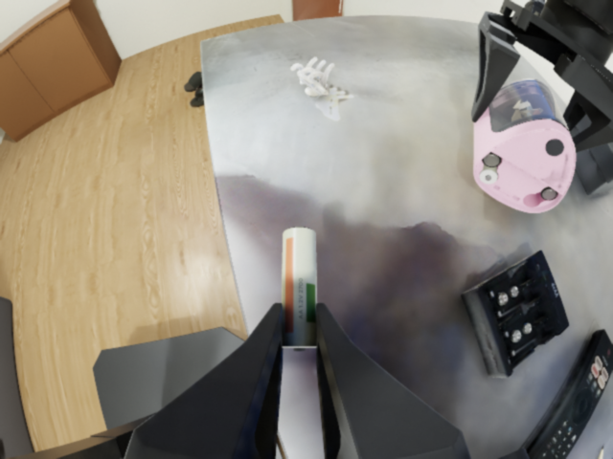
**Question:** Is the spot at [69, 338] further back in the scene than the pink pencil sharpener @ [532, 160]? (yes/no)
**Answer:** Yes

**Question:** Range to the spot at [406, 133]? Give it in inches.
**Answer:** It's roughly 9.2 in from the lens.

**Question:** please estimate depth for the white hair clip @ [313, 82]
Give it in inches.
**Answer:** 8.3 in from the camera.

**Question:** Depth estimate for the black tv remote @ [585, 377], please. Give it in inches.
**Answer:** The camera is 5.1 in from the black tv remote @ [585, 377].

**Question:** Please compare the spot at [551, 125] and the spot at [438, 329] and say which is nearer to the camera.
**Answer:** The spot at [551, 125] is closest.

